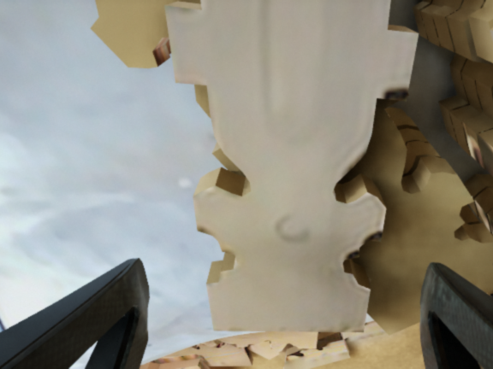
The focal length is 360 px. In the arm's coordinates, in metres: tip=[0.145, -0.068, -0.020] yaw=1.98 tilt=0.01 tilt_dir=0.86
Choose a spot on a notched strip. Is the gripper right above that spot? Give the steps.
Notched strip: pixel (491, 114)
Where the gripper would land: (284, 219)
Gap right in the picture ≈ 0.082 m
Gap up in the picture ≈ 0.024 m
Picture right, in the arm's axes = (cos(yaw), sin(yaw)) = (cos(1.98), sin(1.98)) = (-0.398, 0.917)
Picture up, in the arm's axes = (-sin(yaw), cos(yaw)) = (-0.917, -0.398)
Move = gap right × picture right + gap up × picture up = 0.082 × (-0.398, 0.917) + 0.024 × (-0.917, -0.398) = (-0.055, 0.066) m
New position = tip + move = (0.145, -0.068) + (-0.055, 0.066) = (0.090, -0.002) m
Distance to move = √((-0.055)² + 0.066²) = 0.086 m
Lined up (within 0.02 m)? 0.086 ≥ 0.02, so no
